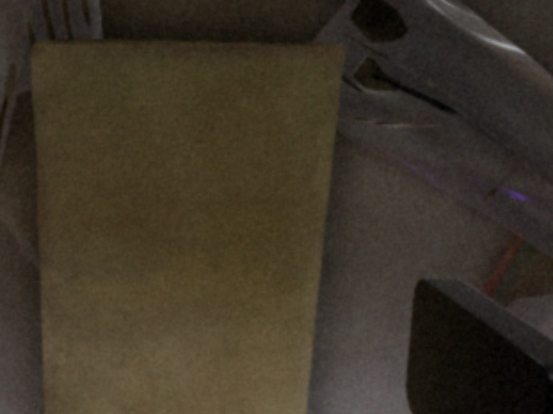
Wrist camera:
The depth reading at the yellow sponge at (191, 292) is 15.8 centimeters.
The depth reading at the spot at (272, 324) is 16.4 centimeters.
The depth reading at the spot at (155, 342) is 15.9 centimeters.
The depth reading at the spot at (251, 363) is 16.6 centimeters.
